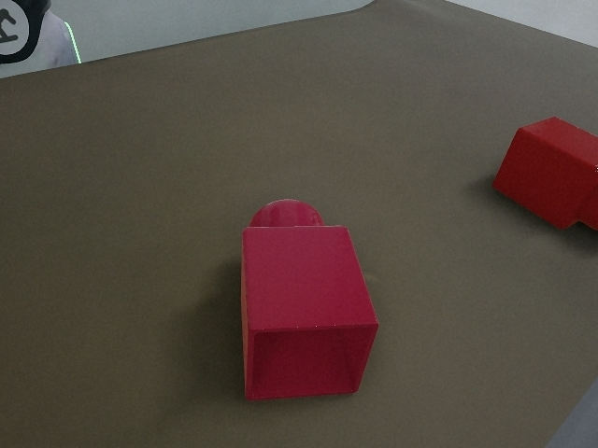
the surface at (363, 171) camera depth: 22.4 centimetres
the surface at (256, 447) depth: 11.8 centimetres
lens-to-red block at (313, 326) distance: 10.9 centimetres
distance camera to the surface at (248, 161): 22.0 centimetres
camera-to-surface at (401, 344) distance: 14.7 centimetres
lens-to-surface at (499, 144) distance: 26.3 centimetres
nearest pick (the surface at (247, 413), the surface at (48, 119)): The surface at (247, 413)
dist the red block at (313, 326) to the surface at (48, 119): 19.4 centimetres
